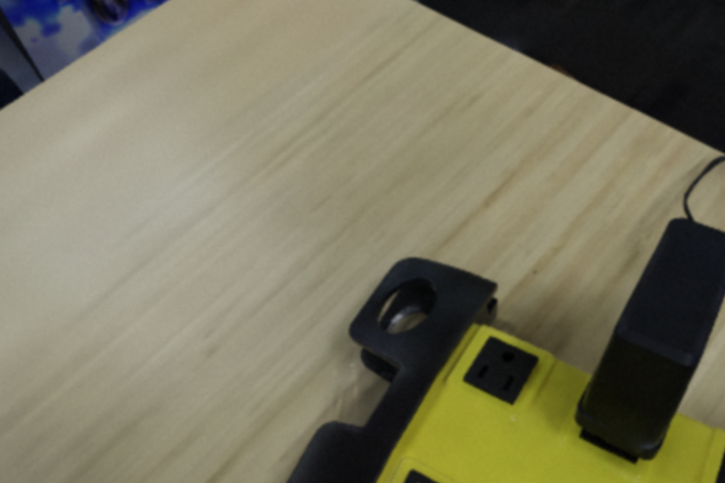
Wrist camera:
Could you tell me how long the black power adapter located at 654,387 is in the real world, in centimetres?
9.5 centimetres.
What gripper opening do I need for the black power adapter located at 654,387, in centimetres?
3.0 centimetres.
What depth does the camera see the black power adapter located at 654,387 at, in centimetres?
22.8 centimetres.
